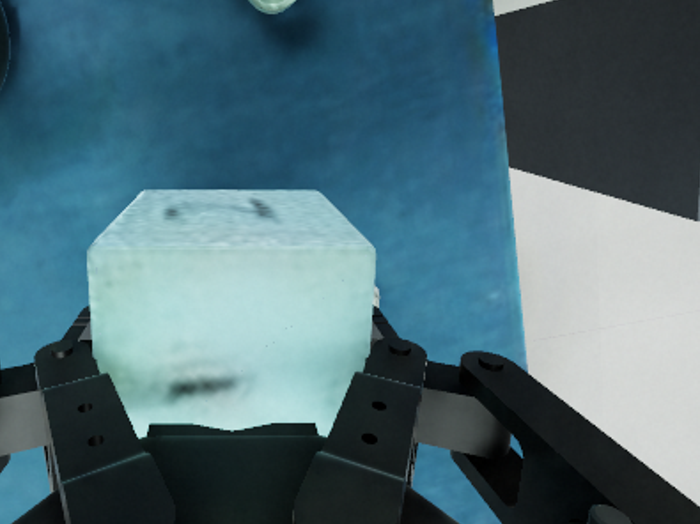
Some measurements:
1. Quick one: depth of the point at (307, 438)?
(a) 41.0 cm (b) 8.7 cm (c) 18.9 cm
b
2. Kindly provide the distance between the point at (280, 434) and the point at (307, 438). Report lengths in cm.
0.5 cm
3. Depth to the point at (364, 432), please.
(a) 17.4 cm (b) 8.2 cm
b
